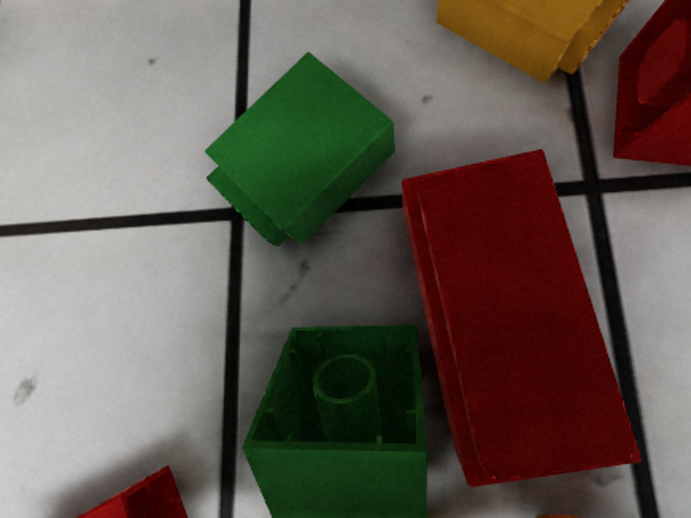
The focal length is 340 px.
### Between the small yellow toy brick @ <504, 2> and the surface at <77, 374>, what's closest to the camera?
the small yellow toy brick @ <504, 2>

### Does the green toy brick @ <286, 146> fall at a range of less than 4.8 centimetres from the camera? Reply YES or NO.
NO

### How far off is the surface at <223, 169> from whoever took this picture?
8.8 centimetres

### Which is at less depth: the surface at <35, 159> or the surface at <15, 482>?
the surface at <15, 482>

